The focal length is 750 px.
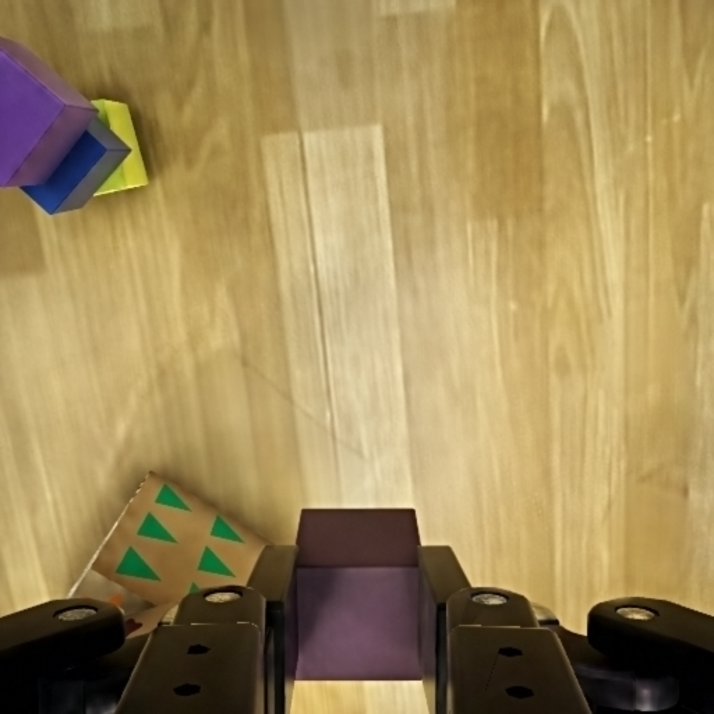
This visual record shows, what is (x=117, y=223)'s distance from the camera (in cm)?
25.7

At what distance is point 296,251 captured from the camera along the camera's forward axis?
26.0cm

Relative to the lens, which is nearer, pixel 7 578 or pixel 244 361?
pixel 244 361

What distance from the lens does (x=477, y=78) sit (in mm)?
246

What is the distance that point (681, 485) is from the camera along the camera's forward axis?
0.29 m

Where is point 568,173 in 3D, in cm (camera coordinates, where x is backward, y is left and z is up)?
(-25.4, -7.2, 6.2)

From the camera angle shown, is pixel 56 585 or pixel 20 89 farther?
pixel 56 585

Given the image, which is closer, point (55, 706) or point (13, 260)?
point (55, 706)

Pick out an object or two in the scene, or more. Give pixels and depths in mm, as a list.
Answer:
- yellow block (123, 124): 237 mm
- dull purple block (347, 619): 144 mm
- blue block (69, 181): 203 mm

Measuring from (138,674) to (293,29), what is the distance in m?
0.22

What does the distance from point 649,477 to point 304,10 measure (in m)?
0.21

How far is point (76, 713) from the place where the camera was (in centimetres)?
9.4

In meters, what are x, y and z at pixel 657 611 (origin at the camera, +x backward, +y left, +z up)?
(-0.098, -0.039, -0.033)

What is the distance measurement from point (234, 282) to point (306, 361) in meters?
0.04

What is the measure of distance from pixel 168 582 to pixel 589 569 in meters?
0.16

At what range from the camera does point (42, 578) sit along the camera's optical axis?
0.29 m

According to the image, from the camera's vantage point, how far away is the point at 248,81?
245 millimetres

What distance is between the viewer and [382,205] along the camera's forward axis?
10.10 inches
